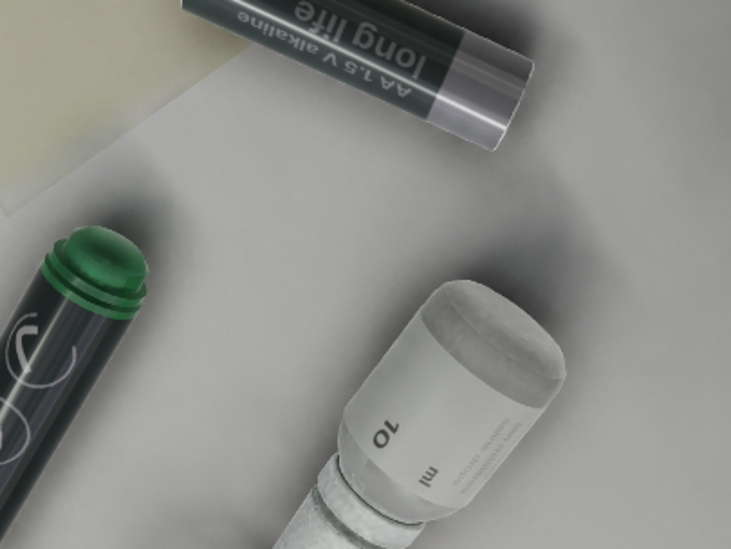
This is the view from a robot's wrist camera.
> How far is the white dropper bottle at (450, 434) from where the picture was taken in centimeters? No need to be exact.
About 18 centimeters
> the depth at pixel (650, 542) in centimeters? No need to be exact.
About 20 centimeters
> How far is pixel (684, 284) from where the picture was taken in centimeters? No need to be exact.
About 19 centimeters
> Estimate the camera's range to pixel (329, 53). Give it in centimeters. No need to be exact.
About 18 centimeters
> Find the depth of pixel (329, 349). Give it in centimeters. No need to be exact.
About 20 centimeters
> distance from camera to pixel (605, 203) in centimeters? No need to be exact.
About 19 centimeters
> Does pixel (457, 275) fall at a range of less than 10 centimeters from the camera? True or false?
False
